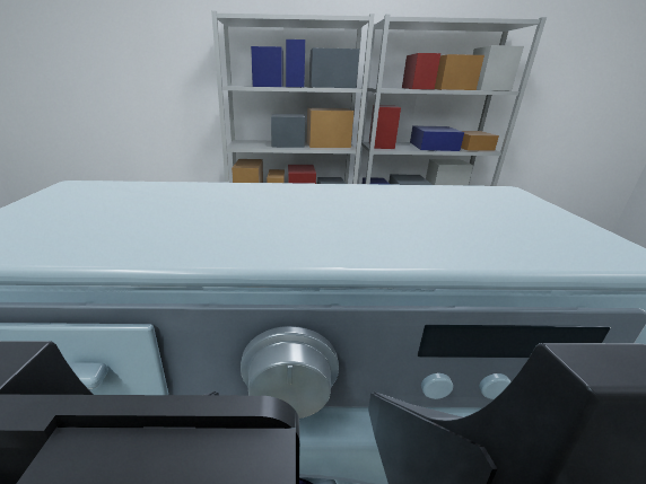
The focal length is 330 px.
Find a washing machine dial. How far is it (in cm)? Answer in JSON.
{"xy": [304, 385], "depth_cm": 15.2}
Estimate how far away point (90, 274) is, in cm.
14.7
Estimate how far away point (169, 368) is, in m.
0.17
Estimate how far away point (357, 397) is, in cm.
18.3
